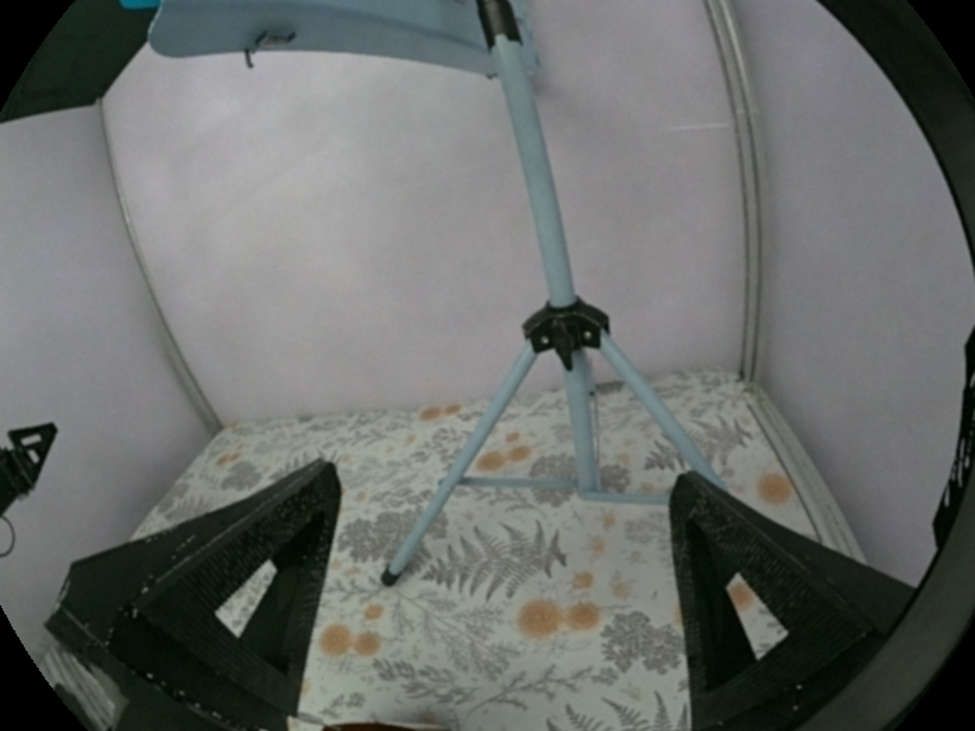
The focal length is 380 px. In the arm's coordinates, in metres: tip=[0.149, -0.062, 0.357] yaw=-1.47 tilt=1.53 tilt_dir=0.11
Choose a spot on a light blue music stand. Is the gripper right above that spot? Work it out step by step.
Light blue music stand: pixel (456, 6)
Spot straight below the gripper: (575, 689)
Offset right in the picture ~ 0.010 m (measured in the arm's xy plane; from this camera angle, the point appears left of the landing spot)
Offset up in the picture ~ 0.227 m
Picture right, in the arm's axes = (cos(yaw), sin(yaw)) = (cos(-1.47), sin(-1.47)) = (0.101, -0.995)
Picture up, in the arm's axes = (-sin(yaw), cos(yaw)) = (0.995, 0.101)
Move = offset right * picture right + offset up * picture up = 0.010 * (0.101, -0.995) + 0.227 * (0.995, 0.101) = (0.227, 0.013) m
New position = tip + move = (0.149, -0.062) + (0.227, 0.013) = (0.376, -0.049) m
Length of the move = sqrt(0.227**2 + 0.013**2) = 0.227 m
Lined up (within 0.02 m)? 0.227 >= 0.02, so no
